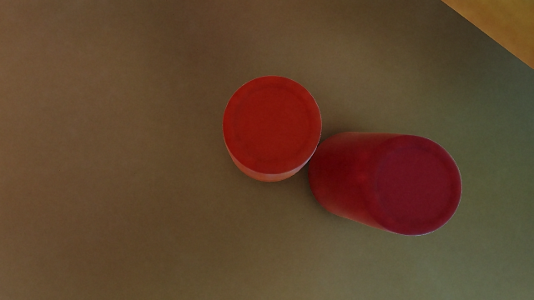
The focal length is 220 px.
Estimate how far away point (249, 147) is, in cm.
11.3
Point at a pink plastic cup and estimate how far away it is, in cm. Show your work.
Location: (395, 197)
Opposite edges: (375, 228), (394, 133)
Span in the image = √((394 − 375)² + (228 − 133)²) = 97 px
Real span ≈ 5.3 cm
Depth = focal length × real span ÷ span in the image = 220 × 5.3 ÷ 97 = 12.0 cm
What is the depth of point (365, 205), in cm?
11.4
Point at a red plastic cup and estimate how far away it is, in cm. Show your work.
Location: (277, 143)
Opposite edges: (234, 163), (307, 90)
Span in the image = √((307 − 234)² + (163 − 90)²) = 103 px
Real span ≈ 5.5 cm
Depth = focal length × real span ÷ span in the image = 220 × 5.5 ÷ 103 = 11.7 cm
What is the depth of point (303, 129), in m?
0.113
